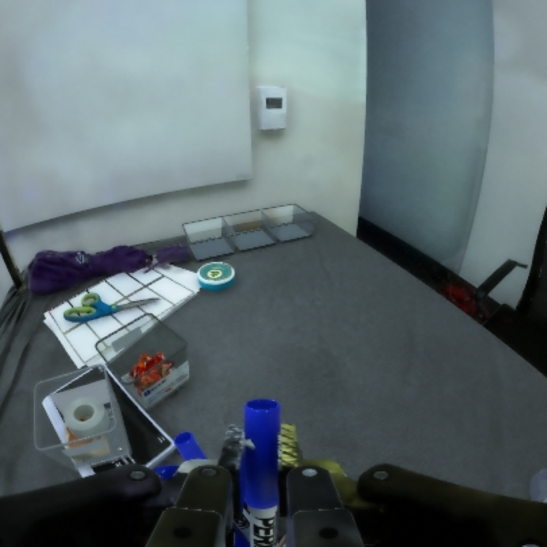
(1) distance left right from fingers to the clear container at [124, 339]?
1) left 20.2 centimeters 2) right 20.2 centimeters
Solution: 1)
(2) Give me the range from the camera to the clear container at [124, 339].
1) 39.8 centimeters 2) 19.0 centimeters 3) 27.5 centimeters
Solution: 1)
